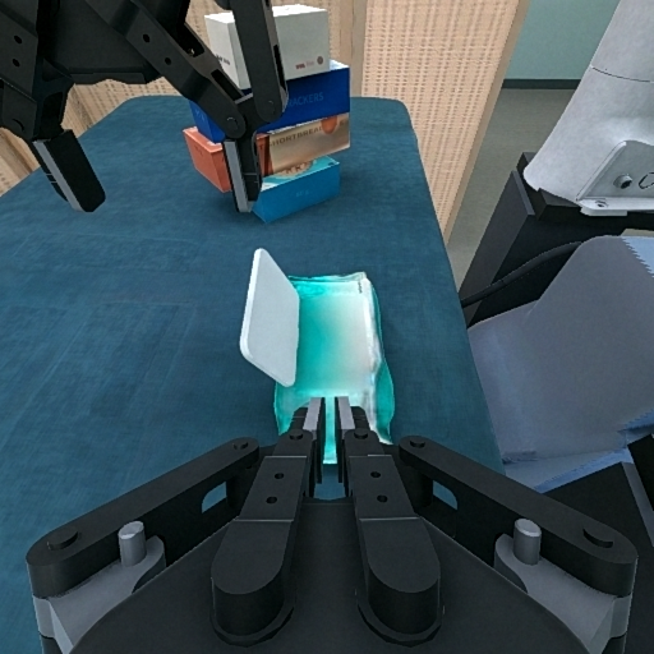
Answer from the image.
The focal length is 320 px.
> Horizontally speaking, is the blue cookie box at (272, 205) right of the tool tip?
no
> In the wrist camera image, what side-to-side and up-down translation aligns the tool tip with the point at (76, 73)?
Shift 10.8 cm to the left and 15.3 cm up.
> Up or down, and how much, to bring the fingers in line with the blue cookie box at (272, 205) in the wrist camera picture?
A correction of 17.1 cm up.
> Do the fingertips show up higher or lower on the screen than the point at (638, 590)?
In the picture, the fingertips appear higher than the point at (638, 590).
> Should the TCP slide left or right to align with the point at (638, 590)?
Easy: right.
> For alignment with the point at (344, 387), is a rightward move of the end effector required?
yes
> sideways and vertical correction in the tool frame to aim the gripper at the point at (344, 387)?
The sideways and vertical offset from the gripper's axis to the point at (344, 387) is 1.1 cm to the right and 2.0 cm down.
